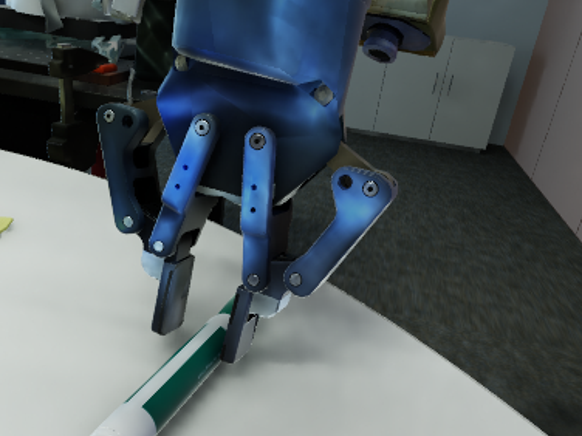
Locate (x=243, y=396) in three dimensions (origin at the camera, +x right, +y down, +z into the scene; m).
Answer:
(-0.021, 0.080, 0.232)

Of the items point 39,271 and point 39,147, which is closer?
point 39,271

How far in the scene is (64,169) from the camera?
46.0 centimetres

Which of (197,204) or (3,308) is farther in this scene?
(3,308)

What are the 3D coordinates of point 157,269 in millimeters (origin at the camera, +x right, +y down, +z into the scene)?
(-62, 24, 240)

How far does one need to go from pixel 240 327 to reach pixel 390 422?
0.078 m

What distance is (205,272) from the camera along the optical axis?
1.076 feet

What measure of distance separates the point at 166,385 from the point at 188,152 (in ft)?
0.311

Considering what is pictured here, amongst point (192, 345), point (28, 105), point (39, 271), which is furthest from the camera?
point (28, 105)

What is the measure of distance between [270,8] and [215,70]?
0.136ft

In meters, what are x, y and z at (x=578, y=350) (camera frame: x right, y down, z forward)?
(0.878, 0.407, 1.646)

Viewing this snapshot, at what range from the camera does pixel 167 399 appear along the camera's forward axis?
7.99 inches

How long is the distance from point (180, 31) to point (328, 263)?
104mm

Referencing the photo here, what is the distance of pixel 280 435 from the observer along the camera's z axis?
21.5 centimetres

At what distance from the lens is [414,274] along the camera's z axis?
196.4 centimetres

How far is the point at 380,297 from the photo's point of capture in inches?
69.78

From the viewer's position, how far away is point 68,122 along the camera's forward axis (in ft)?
1.914

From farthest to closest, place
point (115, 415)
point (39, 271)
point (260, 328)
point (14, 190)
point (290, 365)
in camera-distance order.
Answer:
1. point (14, 190)
2. point (39, 271)
3. point (260, 328)
4. point (290, 365)
5. point (115, 415)

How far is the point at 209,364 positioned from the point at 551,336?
173.2 cm

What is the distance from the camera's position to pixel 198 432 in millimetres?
210

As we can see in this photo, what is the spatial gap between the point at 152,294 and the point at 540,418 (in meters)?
1.332

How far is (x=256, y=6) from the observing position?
0.593 feet

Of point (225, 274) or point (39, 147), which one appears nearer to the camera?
point (225, 274)
